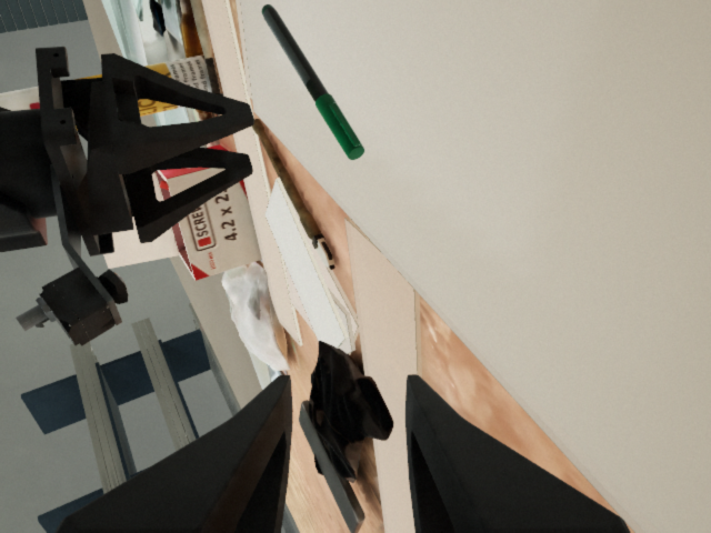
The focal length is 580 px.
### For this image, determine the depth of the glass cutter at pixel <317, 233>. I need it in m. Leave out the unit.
0.487

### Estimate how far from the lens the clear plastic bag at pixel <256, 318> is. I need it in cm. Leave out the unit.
70.5

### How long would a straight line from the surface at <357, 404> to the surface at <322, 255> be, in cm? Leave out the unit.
12.7

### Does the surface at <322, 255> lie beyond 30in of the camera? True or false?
false

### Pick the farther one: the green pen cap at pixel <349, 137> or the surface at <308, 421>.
surface at <308, 421>

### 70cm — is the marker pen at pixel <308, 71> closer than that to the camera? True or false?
true

